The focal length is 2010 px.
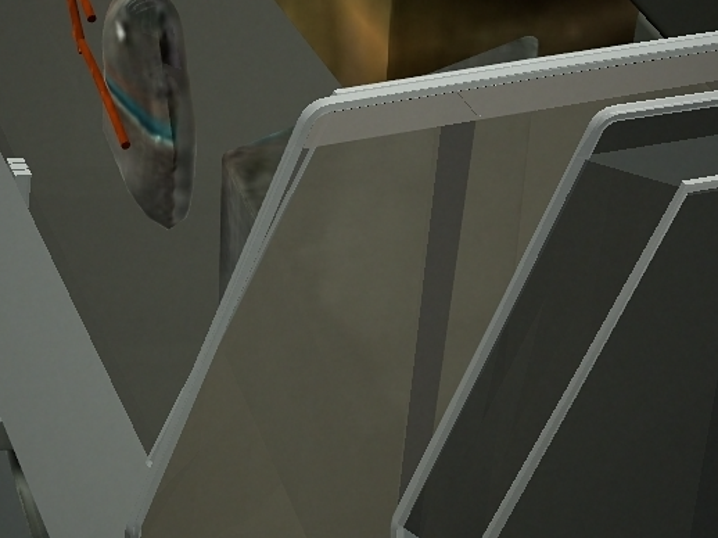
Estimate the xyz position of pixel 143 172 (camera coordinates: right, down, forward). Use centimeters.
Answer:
(-4.1, -1.8, 37.9)

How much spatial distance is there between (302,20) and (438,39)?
0.054 m

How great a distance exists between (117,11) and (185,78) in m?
0.018

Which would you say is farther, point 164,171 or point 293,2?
point 293,2

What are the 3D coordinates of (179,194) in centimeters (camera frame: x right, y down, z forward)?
(-3.4, -1.4, 38.3)

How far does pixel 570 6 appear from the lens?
1.540 feet

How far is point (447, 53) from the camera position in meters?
0.463

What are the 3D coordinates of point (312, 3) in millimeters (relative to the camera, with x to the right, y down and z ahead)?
(-11, -65, 494)

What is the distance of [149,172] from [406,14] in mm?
97

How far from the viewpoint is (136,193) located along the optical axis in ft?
1.255

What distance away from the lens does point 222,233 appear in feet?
1.272

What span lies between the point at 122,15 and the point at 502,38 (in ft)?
0.402

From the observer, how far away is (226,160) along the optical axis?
0.378 m

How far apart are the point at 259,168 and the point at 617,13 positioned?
0.135 meters

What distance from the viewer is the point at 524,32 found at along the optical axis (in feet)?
1.537

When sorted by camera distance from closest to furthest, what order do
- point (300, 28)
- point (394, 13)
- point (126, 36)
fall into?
point (126, 36)
point (394, 13)
point (300, 28)

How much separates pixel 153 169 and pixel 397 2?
9.5 cm

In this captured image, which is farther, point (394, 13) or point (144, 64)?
point (394, 13)

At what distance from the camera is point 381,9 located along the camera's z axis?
454mm

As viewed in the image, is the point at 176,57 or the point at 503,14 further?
the point at 503,14

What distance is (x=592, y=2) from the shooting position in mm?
471

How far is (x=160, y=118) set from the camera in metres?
0.373

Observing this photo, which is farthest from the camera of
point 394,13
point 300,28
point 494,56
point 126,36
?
point 300,28
